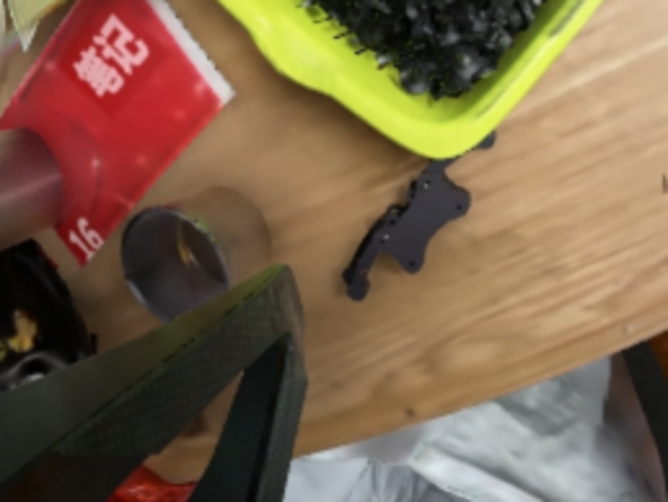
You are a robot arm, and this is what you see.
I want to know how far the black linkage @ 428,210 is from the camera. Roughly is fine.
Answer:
11 inches or so.
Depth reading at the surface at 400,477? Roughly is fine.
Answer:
Approximately 25 inches.
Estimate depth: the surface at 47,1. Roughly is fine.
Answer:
14 inches from the camera.
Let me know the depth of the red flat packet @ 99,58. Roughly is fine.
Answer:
Somewhere near 14 inches.
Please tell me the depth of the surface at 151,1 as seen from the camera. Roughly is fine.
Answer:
13 inches, roughly.
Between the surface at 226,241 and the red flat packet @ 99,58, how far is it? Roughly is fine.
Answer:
Approximately 6 inches.
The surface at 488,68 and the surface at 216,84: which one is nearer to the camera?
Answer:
The nearer one is the surface at 488,68.
